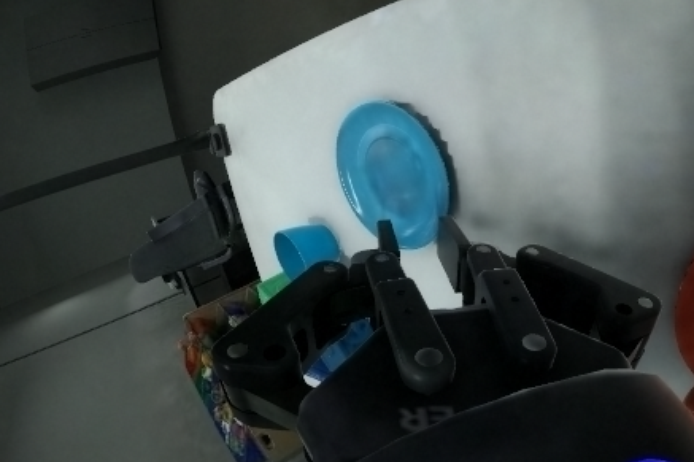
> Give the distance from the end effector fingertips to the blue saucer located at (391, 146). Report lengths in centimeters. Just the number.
6.7
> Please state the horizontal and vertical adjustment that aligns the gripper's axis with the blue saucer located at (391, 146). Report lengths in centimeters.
0.6 to the left, 3.4 up
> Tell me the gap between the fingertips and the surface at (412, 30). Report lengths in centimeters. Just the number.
10.9
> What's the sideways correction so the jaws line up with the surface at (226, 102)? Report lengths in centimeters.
19.1 to the left
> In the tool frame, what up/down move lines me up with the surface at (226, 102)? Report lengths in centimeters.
5.6 up
